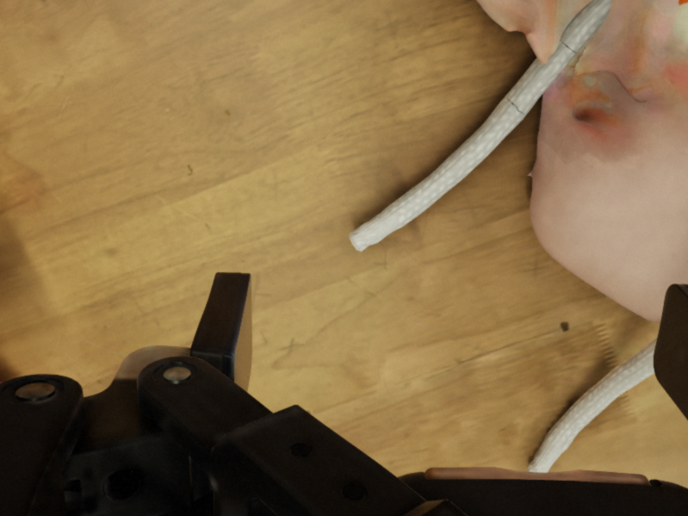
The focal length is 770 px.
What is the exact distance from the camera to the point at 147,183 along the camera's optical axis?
407 millimetres

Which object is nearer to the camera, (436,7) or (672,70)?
(672,70)

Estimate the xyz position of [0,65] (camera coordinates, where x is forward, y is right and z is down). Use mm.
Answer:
(381, -172, -97)

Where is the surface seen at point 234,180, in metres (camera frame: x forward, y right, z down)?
(0.406, -0.058, -0.041)

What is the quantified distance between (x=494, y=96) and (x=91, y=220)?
222mm

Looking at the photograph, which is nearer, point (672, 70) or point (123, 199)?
point (672, 70)

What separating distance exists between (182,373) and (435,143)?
30.3cm

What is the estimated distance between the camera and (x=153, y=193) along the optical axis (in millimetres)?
409

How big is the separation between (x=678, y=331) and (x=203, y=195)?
0.295m

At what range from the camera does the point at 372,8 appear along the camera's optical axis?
371 mm

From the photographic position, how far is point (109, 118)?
0.393 meters

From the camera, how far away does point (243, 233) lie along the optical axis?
418 millimetres

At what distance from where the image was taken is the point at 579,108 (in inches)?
14.91

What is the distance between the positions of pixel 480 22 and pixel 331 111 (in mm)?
85

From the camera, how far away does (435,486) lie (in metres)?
0.097

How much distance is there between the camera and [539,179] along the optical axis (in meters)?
0.380

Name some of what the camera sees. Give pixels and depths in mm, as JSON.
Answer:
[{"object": "white rope", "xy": [414, 197], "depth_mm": 391}]

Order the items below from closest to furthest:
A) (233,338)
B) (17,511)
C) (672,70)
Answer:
(17,511)
(233,338)
(672,70)
